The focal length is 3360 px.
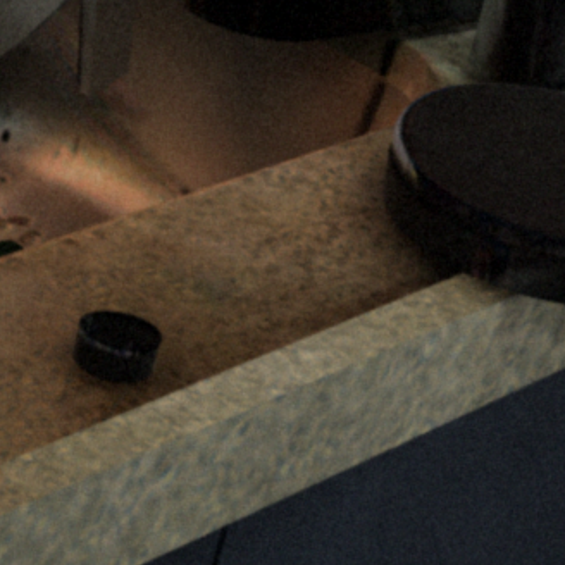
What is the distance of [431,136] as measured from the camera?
1334 mm

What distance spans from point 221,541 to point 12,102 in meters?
0.426

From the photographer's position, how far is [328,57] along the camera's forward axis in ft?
4.988

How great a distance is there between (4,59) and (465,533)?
0.361 metres

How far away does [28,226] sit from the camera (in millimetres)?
1607

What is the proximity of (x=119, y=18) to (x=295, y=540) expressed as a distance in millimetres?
222

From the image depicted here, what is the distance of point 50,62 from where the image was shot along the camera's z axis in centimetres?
162.3

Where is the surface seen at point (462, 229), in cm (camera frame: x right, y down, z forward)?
(6.9, -2.0, 128.0)

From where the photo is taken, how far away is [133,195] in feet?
5.275

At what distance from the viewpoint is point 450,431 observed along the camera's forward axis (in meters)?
1.372

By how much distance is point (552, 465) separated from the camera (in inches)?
57.68

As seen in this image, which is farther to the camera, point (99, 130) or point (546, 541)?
point (99, 130)

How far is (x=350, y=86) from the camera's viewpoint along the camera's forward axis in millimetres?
1516

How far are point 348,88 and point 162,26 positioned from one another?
111mm

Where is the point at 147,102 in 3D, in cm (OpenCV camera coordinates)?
(-6.4, -8.5, 159.4)

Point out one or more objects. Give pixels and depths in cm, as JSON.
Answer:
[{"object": "small black cap", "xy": [121, 345], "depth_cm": 118.9}]
